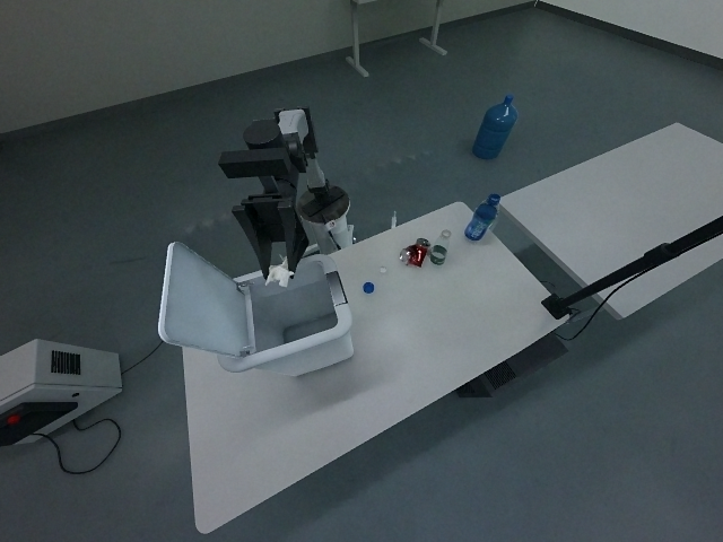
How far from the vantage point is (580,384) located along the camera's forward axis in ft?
4.312

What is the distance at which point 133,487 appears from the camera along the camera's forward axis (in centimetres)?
118.3

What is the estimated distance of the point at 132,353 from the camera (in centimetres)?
151.3

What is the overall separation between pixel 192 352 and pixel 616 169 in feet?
6.275

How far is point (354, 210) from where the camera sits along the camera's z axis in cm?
203.5

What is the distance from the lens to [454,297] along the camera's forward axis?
0.809m

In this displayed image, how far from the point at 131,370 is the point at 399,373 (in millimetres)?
1769

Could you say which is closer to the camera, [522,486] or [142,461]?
[522,486]

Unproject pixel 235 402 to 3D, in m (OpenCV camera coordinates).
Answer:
(-0.370, 0.387, 0.682)

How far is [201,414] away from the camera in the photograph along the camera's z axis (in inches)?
26.38

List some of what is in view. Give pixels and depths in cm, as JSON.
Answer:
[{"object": "control box", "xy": [69, 390], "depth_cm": 114.3}, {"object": "crumpled white paper", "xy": [285, 273], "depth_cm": 37.8}, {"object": "plastic bottle", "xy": [485, 210], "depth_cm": 76.8}, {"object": "crushed red soda can", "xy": [409, 256], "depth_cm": 84.4}, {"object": "white trash can", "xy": [270, 328], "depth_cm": 68.2}]

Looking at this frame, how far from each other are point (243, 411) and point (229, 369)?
0.366 m

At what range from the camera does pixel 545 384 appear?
4.337 ft

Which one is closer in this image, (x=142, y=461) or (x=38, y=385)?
(x=38, y=385)

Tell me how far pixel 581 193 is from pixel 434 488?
5.017 feet

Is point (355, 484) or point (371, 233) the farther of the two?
point (371, 233)

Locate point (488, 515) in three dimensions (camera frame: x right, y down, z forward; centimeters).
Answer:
(58.9, 113.4, 107.5)

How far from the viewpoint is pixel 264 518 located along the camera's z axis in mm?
1104
